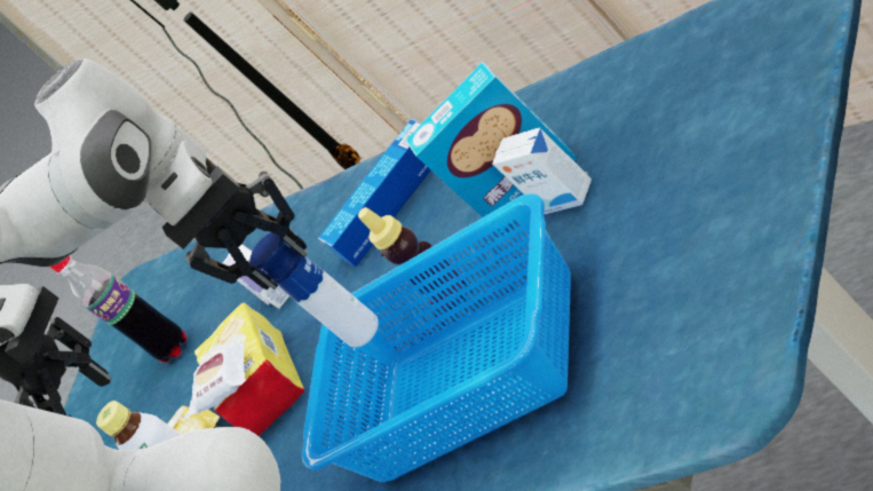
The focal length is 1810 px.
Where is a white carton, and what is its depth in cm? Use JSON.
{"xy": [528, 173], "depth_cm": 216.8}
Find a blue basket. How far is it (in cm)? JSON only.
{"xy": [541, 361], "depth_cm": 196.0}
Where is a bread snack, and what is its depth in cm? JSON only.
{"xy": [216, 385], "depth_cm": 234.5}
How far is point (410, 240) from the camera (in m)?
2.206
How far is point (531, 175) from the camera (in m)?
2.170
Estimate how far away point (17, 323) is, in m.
2.083
